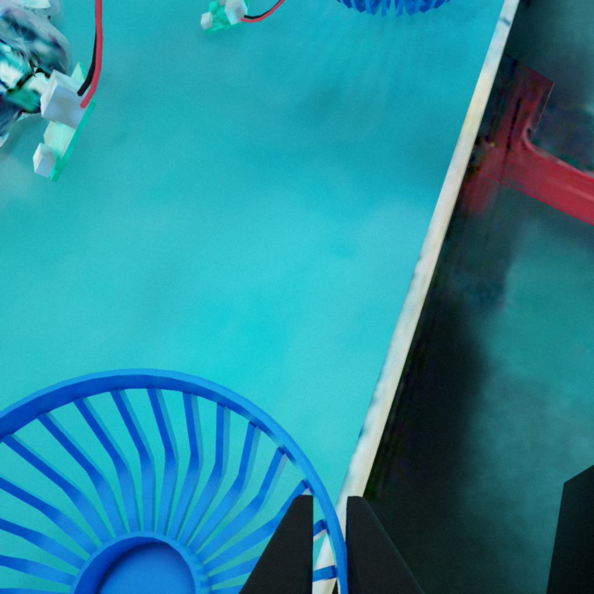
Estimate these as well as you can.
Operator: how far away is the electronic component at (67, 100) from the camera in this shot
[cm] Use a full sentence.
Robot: The depth at the electronic component at (67, 100) is 11.2 cm.
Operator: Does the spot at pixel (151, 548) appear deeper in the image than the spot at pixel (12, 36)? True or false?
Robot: false
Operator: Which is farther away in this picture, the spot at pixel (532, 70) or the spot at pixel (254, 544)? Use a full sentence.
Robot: Out of the spot at pixel (532, 70) and the spot at pixel (254, 544), the one further from the camera is the spot at pixel (532, 70).
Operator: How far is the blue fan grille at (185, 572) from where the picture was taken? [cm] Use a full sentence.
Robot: The range from the camera to the blue fan grille at (185, 572) is 12.6 cm.
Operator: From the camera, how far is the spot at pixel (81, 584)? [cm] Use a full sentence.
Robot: Seen from the camera, the spot at pixel (81, 584) lies at a depth of 11.7 cm.
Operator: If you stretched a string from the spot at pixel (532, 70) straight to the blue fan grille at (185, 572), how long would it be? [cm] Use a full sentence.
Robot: The straight-line distance between the spot at pixel (532, 70) and the blue fan grille at (185, 572) is 83.5 cm.
